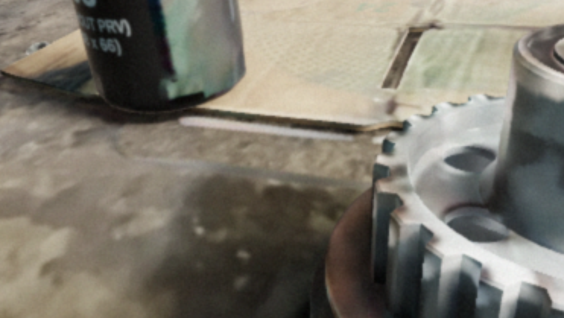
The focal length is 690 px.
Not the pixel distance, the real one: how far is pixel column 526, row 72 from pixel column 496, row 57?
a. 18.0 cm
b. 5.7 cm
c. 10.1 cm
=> a
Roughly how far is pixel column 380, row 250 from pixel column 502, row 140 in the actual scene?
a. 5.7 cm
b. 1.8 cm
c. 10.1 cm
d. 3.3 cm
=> d
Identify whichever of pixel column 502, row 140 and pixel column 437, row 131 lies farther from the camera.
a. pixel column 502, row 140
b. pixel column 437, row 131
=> b
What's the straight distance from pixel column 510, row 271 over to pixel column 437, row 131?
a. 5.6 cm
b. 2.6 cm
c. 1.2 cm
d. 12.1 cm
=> a
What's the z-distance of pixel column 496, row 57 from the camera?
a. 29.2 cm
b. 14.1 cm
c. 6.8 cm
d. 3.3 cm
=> a
